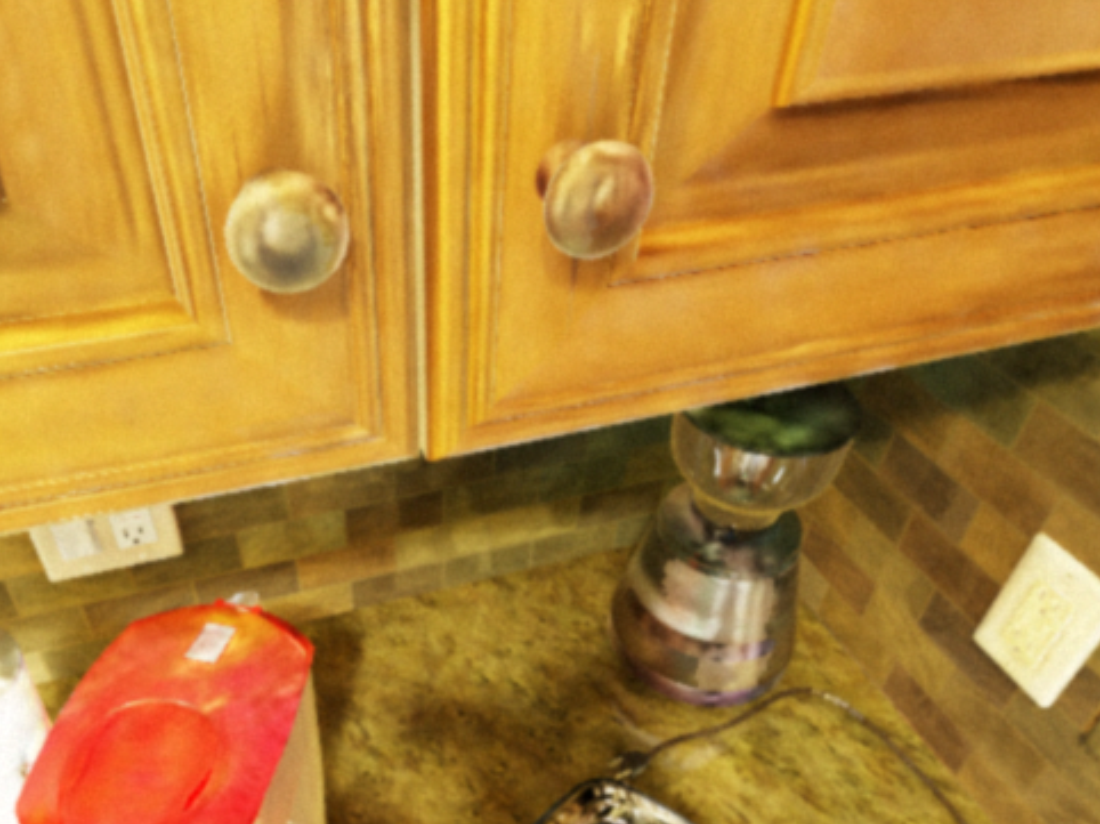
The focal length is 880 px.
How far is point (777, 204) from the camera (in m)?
0.278
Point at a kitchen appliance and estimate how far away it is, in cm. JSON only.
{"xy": [722, 649], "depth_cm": 79.0}
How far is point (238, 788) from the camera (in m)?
0.486
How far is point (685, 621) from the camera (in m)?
0.791
